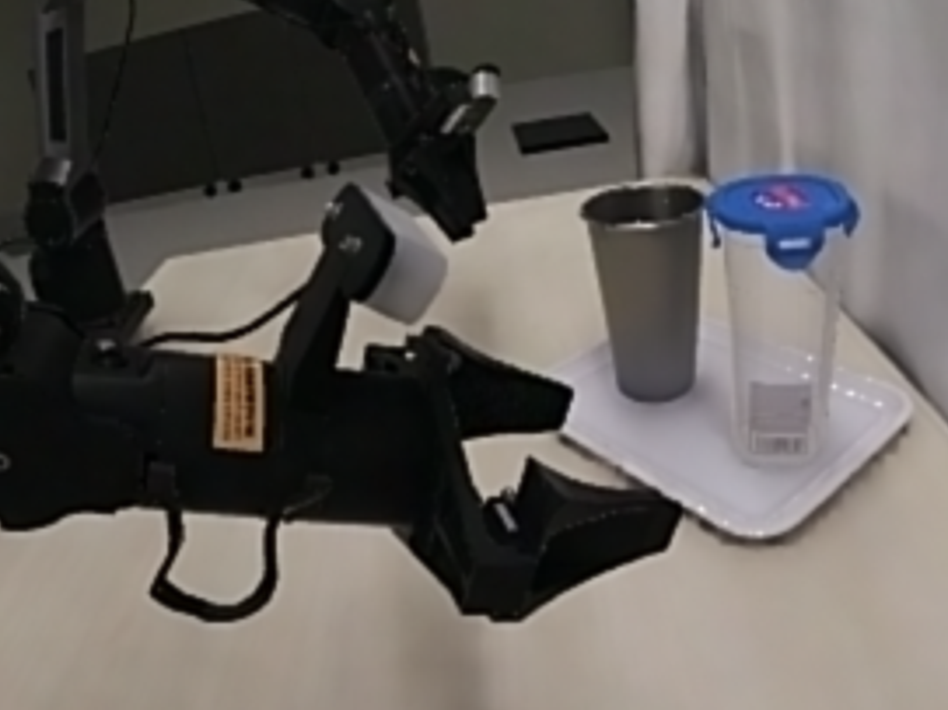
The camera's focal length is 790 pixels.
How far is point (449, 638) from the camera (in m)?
0.391
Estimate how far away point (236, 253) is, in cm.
110.1
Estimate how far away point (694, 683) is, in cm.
32.5
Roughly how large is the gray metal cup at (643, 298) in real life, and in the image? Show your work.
Physical size ≈ 16.1 cm
Edge pixels: (643, 182), (643, 401)
Apparent size = 401 - 182 = 219 px
